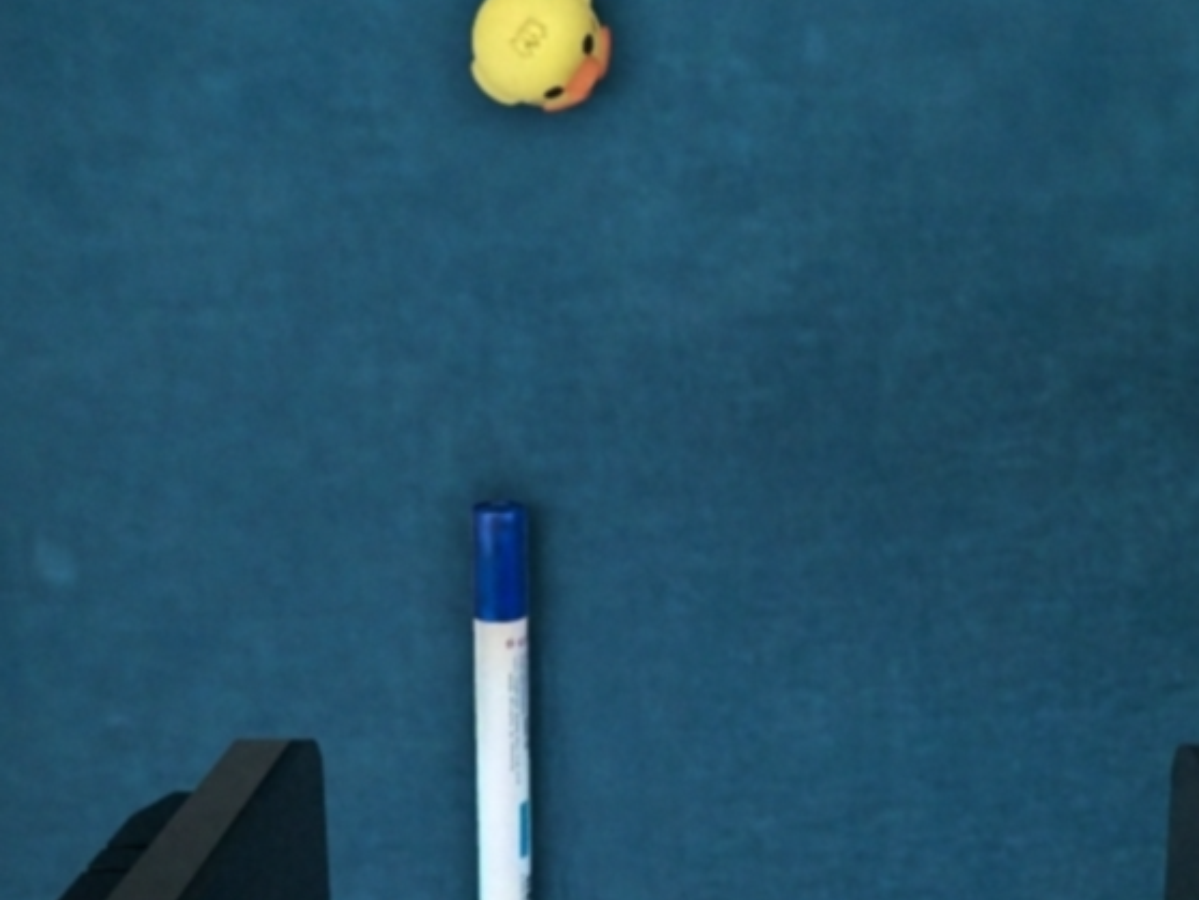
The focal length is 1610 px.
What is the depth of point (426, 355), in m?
0.428
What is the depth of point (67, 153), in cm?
42.4
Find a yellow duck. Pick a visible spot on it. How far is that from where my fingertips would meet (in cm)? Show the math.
Where the fingertips would meet: pixel (743, 823), depth: about 15.1 cm
Yellow duck: pixel (525, 28), depth: about 37.9 cm
Forward = object depth - fingertip depth = 37.9 - 15.1 = 22.8 cm
Right of the fingertips: about -4.4 cm
Down from the fingertips: about -13.2 cm
Distance = sqrt(forward^2 + right^2 + down^2) = sqrt(22.8^2 + (-4.4)^2 + (-13.2)^2) = 26.7 cm
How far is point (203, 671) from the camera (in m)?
0.448
